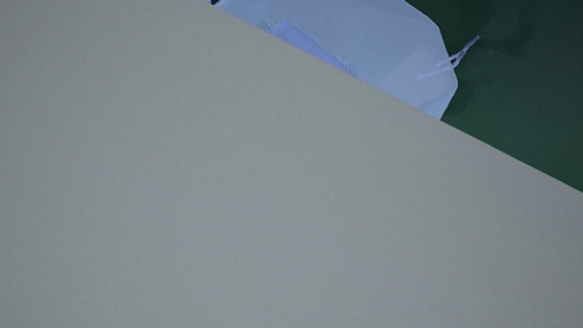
what is distance of the spot at [459, 55] to the camera
92 cm
